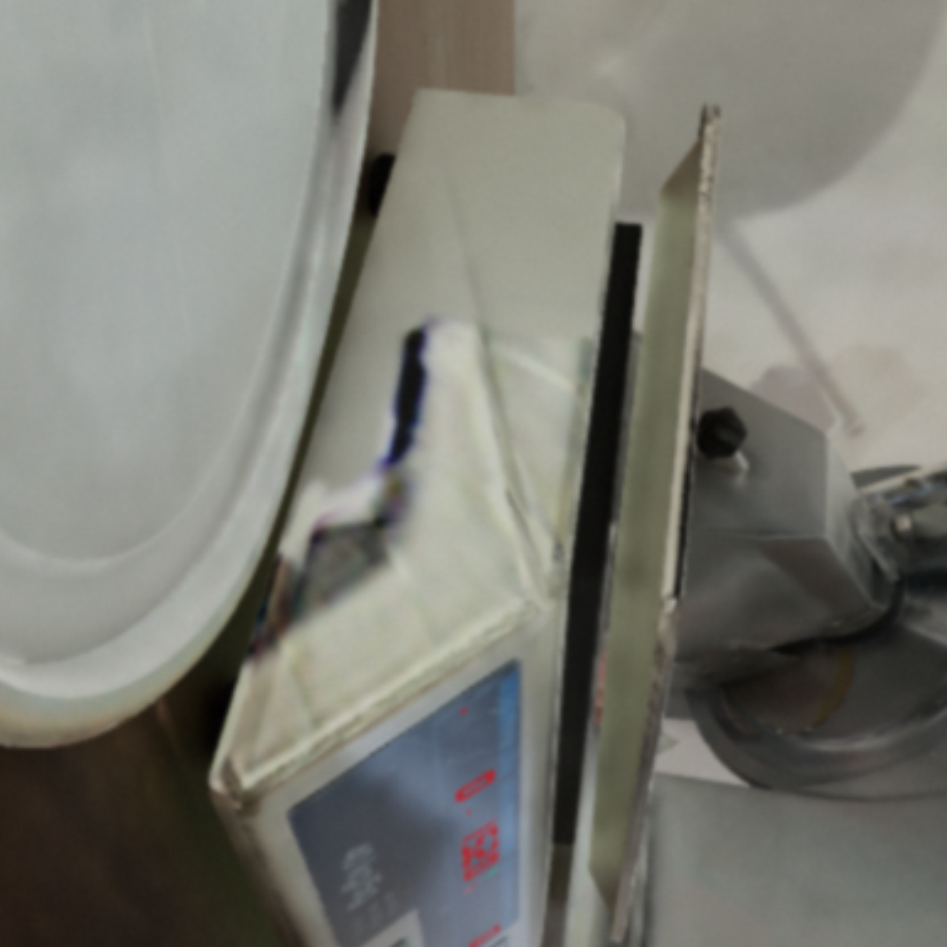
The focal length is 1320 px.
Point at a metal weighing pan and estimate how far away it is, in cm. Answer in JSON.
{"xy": [672, 291], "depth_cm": 46.4}
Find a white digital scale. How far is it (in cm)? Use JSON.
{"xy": [370, 869], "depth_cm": 41.7}
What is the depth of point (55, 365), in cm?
23.7
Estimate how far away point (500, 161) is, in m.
0.49
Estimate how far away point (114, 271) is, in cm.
25.7
